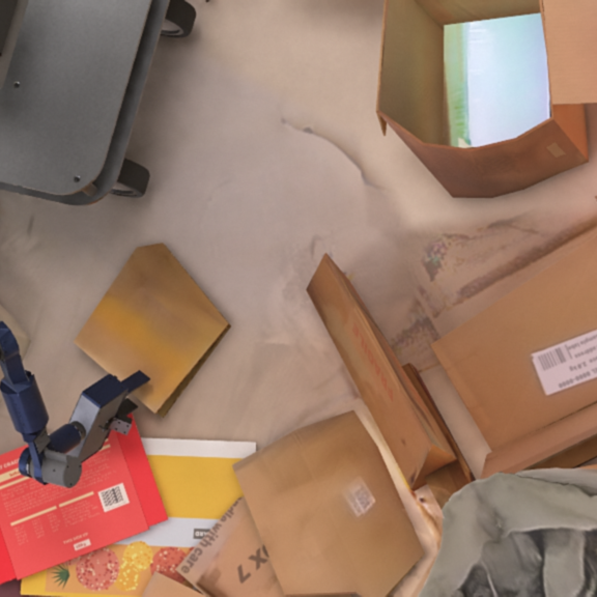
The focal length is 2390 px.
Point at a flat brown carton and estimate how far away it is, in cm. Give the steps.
Pixel: (320, 520)
Opposite edges: (265, 546), (396, 488)
Size in pixels = √((396 − 265)² + (546 − 488)²) = 143 px
Real size ≈ 25.2 cm
Distance = focal length × real size ÷ size in pixels = 2390 × 25.2 ÷ 143 = 421.2 cm
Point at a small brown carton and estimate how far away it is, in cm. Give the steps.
Pixel: (162, 343)
Opposite edges: (107, 290), (205, 362)
Size in pixels = √((205 − 107)² + (362 − 290)²) = 122 px
Real size ≈ 22.5 cm
Distance = focal length × real size ÷ size in pixels = 2390 × 22.5 ÷ 122 = 440.8 cm
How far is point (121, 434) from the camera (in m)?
4.296
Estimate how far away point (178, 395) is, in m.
4.314
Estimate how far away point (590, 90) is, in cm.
401.9
